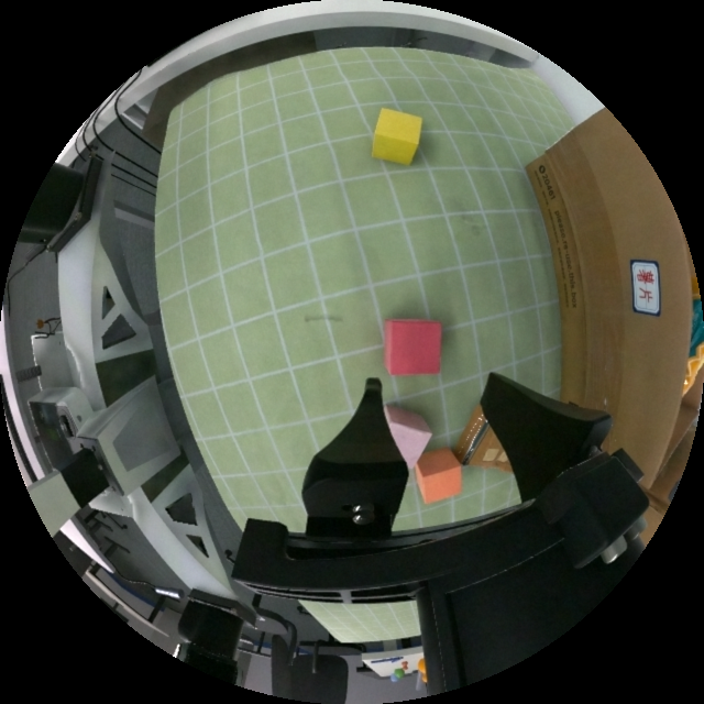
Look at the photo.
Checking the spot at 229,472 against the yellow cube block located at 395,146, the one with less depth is the yellow cube block located at 395,146.
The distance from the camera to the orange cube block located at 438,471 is 17.5 cm.
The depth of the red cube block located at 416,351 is 15.7 cm.
